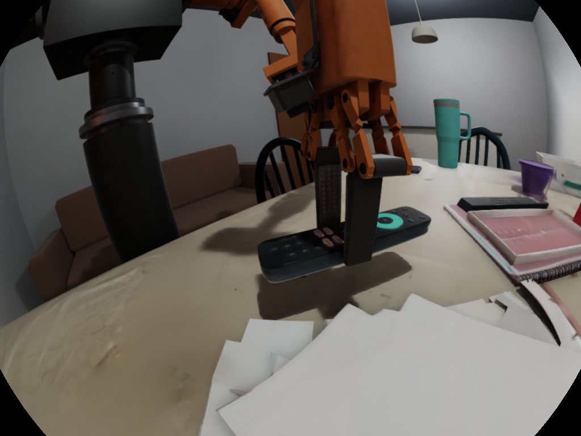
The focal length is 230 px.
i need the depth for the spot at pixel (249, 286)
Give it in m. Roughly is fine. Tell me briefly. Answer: Around 0.23 metres.
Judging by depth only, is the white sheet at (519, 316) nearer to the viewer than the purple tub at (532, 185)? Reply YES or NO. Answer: YES
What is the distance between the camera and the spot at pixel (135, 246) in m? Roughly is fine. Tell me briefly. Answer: I'd say 0.35 metres.
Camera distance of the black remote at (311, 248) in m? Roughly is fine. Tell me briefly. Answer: Maybe 0.16 metres.
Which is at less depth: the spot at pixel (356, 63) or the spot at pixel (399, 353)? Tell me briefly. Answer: The spot at pixel (356, 63), I think.
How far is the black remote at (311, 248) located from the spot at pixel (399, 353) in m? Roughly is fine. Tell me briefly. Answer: About 0.10 metres apart.
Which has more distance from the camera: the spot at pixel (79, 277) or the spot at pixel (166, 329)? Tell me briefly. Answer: It's the spot at pixel (79, 277).
